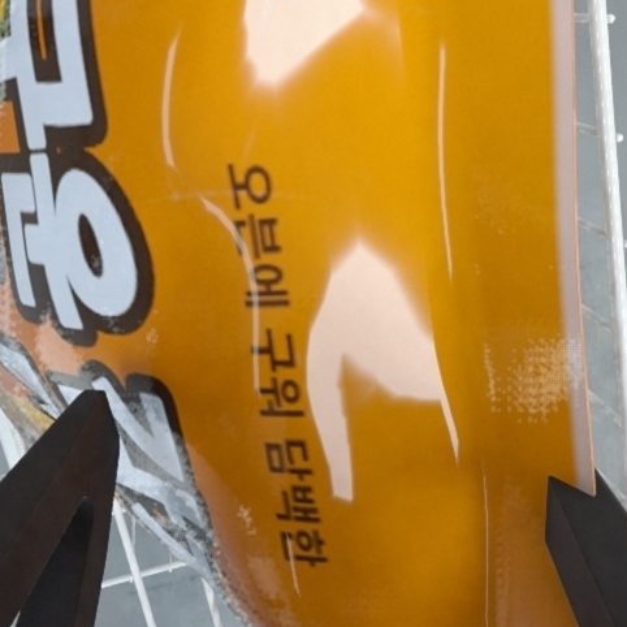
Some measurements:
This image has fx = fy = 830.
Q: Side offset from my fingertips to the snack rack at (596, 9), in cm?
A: 5.9 cm to the right
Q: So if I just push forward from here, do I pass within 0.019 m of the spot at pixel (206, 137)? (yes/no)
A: no
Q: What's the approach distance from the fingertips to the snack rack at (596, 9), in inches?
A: 3.5 in
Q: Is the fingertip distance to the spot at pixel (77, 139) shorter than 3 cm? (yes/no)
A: no
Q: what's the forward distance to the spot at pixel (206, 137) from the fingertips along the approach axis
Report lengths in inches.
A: 0.5 in
